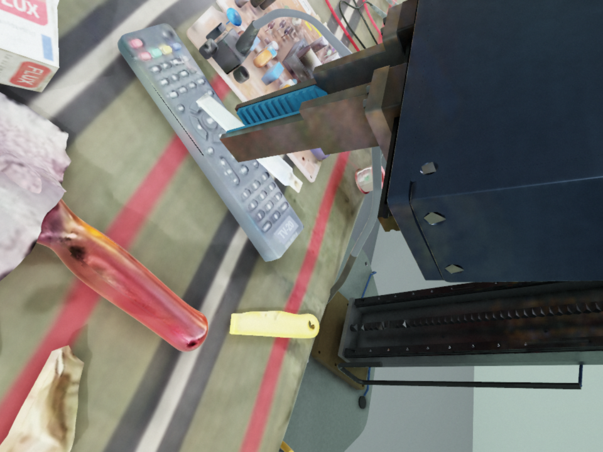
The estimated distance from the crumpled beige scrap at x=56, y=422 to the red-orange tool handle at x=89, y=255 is seven centimetres.
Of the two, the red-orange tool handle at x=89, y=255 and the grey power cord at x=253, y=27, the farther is the grey power cord.
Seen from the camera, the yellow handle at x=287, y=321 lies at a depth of twenty-nine centimetres.
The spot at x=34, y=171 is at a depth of seventeen centimetres.
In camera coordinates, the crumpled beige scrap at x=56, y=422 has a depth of seventeen centimetres.
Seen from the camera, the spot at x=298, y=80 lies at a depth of thirty-eight centimetres.
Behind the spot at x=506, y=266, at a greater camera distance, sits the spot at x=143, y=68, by thirteen centimetres.
